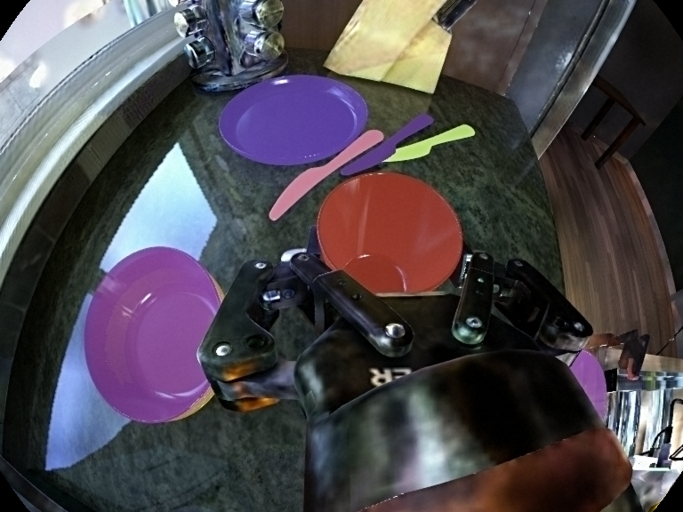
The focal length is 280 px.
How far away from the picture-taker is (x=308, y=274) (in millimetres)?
107

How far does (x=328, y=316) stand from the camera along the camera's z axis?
10.3 cm

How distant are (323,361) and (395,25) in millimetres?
415

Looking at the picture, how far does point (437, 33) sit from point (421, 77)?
0.081m

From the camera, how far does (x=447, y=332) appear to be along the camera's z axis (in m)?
0.083

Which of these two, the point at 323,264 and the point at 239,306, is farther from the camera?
the point at 323,264

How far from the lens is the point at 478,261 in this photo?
11.8cm

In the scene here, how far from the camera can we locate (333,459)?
40 millimetres

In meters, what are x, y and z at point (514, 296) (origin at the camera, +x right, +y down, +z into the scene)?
(0.088, 0.021, 0.122)

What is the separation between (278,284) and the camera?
0.378 ft

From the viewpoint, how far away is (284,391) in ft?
0.247

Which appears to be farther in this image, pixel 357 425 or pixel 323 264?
pixel 323 264

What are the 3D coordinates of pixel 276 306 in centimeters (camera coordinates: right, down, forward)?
(-2.9, 2.2, 12.0)

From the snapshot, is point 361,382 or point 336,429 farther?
point 361,382

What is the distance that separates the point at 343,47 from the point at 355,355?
43.0 centimetres

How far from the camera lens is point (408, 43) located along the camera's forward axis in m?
0.306

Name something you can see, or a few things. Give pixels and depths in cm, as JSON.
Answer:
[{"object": "pink utensil", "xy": [309, 179], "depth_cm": 27.4}, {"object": "purple plate", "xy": [317, 123], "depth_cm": 32.2}, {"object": "wooden knife block", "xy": [389, 26], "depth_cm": 28.9}, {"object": "purple plastic knife", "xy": [382, 149], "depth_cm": 30.0}, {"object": "magenta bowl", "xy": [161, 379], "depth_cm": 16.8}, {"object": "green utensil", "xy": [411, 151], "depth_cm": 30.8}]
